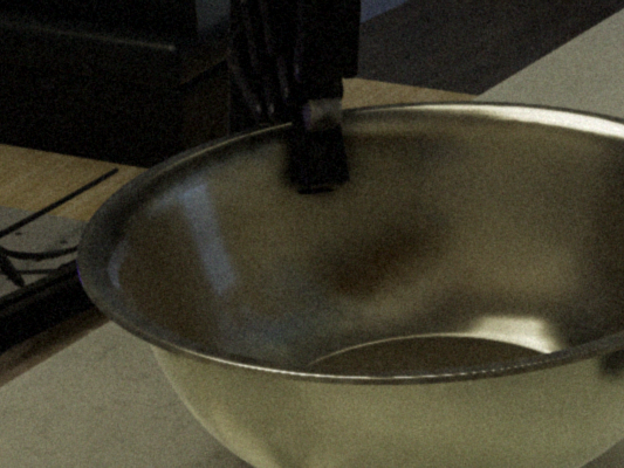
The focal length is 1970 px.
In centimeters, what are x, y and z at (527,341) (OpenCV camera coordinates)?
(9.9, 4.9, 90.9)

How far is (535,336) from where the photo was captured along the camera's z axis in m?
0.908

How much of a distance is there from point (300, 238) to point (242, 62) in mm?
104

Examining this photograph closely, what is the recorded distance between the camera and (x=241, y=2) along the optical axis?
37.70 inches

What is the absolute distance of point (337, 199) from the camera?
93.6 centimetres

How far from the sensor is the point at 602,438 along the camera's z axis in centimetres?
76.3

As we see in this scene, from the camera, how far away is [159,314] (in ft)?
2.796

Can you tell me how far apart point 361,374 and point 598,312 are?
0.229 meters

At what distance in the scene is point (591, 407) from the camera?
74.2cm

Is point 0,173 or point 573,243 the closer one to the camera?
point 573,243

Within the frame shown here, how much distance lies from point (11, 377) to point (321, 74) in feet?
1.600

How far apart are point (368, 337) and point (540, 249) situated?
0.297 feet

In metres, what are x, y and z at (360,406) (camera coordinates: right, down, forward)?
(0.018, 0.063, 0.722)

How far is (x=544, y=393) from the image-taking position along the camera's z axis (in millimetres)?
724

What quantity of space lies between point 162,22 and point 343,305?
0.804 meters

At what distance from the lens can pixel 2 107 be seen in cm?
174.5

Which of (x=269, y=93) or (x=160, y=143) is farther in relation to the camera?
(x=160, y=143)

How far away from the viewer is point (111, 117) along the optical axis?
1705 mm

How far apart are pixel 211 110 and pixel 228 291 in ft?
2.773

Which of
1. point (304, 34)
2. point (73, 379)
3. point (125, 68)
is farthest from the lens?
point (125, 68)

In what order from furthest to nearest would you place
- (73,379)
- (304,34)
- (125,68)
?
(125,68), (73,379), (304,34)

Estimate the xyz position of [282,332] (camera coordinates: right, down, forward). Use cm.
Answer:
(-1.4, 4.6, 91.3)
